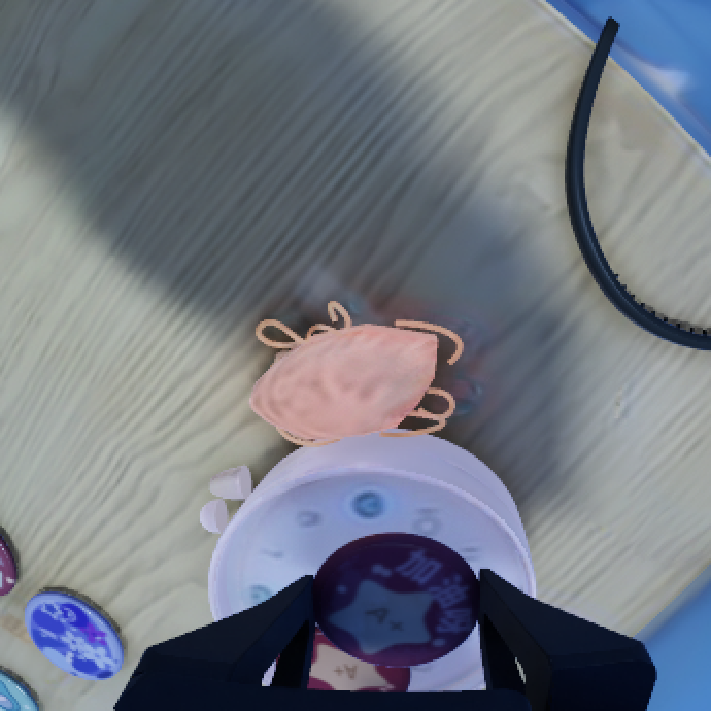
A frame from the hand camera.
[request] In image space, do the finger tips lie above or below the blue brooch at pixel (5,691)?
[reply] above
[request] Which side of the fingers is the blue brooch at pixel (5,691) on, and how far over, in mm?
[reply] left: 235 millimetres
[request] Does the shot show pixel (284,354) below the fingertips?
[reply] no
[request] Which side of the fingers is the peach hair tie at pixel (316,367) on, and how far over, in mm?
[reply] left: 26 millimetres
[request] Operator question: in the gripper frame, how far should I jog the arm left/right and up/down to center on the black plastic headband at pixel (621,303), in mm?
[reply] right: 80 millimetres / up: 77 millimetres
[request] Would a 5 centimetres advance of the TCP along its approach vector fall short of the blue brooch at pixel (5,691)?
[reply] yes
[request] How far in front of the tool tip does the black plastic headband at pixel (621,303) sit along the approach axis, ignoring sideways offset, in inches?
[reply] about 2.2 inches
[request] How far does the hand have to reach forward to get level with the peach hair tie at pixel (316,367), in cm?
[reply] about 4.0 centimetres
